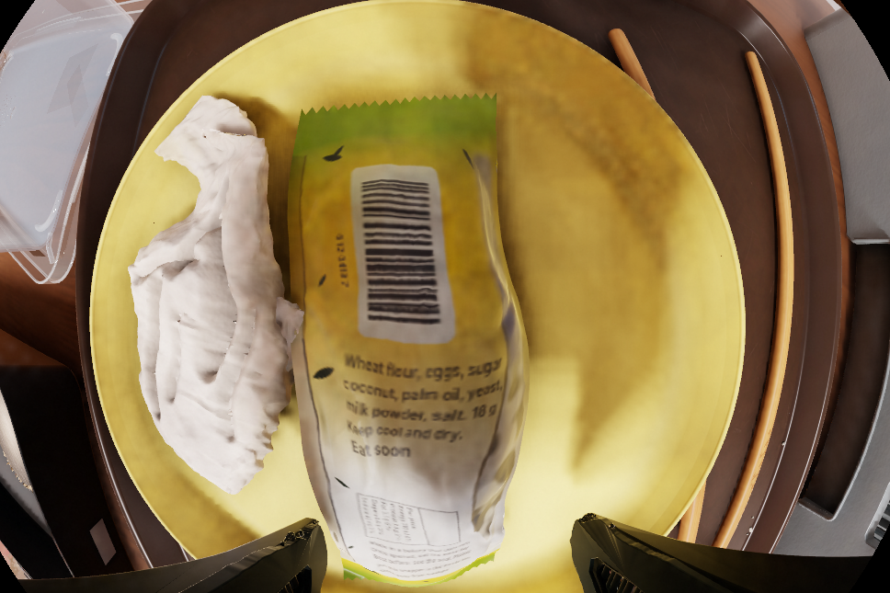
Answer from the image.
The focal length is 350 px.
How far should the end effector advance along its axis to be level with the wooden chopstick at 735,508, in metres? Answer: 0.018 m or so.
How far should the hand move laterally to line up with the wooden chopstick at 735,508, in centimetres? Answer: Roughly 12.2 cm to the right.
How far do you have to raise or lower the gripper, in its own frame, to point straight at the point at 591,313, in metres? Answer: Move the gripper 0.055 m up.
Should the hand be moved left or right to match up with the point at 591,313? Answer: Right, that's it.
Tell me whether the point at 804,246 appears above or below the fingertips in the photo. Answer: In the photo, the point at 804,246 is above the fingertips.
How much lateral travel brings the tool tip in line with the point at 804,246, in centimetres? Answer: 15.6 cm to the right, approximately.
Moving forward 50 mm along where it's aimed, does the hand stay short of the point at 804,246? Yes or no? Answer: no
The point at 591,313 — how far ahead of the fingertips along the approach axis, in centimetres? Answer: 2.0 cm in the pointing direction.
